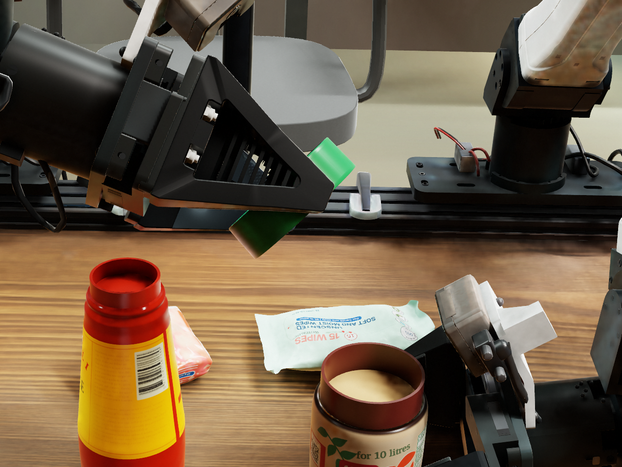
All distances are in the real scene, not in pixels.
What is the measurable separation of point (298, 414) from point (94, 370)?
0.588ft

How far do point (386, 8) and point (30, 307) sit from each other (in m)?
1.310

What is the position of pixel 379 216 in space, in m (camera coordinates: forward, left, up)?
(0.918, -0.059, 0.015)

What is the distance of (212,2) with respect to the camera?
0.503 metres

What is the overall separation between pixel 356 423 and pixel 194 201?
0.189m

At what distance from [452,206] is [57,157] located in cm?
50.8

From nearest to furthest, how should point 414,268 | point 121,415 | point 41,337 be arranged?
1. point 121,415
2. point 41,337
3. point 414,268

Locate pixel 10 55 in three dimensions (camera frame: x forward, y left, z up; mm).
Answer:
(480, 134, 79)

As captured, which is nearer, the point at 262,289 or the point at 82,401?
the point at 82,401

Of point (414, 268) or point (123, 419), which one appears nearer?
point (123, 419)

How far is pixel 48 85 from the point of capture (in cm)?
48.2

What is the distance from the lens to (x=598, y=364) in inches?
24.21

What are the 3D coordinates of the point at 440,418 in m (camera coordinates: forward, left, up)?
(0.696, -0.084, -0.119)

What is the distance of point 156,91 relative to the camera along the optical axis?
47.0 centimetres

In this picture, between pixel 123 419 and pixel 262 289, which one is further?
pixel 262 289

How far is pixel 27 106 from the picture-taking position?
481 mm

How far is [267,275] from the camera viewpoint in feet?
2.833

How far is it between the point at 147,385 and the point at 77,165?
0.139 meters

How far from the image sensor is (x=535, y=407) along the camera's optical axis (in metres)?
0.617

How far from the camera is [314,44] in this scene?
216.1 centimetres

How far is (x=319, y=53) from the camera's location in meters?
2.114

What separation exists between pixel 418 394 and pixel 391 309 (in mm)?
178

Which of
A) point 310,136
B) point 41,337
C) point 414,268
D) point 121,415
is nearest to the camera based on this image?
point 121,415
